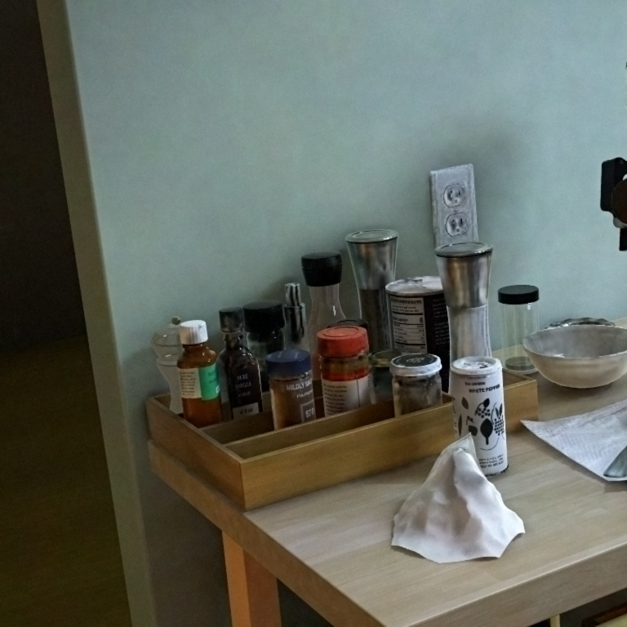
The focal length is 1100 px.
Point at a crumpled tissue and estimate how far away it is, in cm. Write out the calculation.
Pixel: (446, 509)
Edges: (398, 545), (495, 488)
Apparent size = sqrt((495 - 398)^2 + (545 - 488)^2) = 113 px
Real size: about 9.8 cm
Distance = focal length * real size / apparent size = 1100 * 9.8 / 113 = 95.4 cm
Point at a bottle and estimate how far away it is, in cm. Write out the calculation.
Pixel: (203, 381)
Edges: (178, 376), (217, 371)
Apparent size = sqrt((217 - 178)^2 + (376 - 371)^2) = 39 px
Real size: about 4.2 cm
Distance = focal length * real size / apparent size = 1100 * 4.2 / 39 = 118.5 cm
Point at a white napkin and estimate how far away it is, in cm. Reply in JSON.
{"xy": [597, 433], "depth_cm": 116.6}
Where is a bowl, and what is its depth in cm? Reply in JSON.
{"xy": [598, 362], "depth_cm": 126.3}
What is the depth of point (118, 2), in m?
1.19
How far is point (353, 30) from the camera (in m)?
1.33
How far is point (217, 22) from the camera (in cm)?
124.6
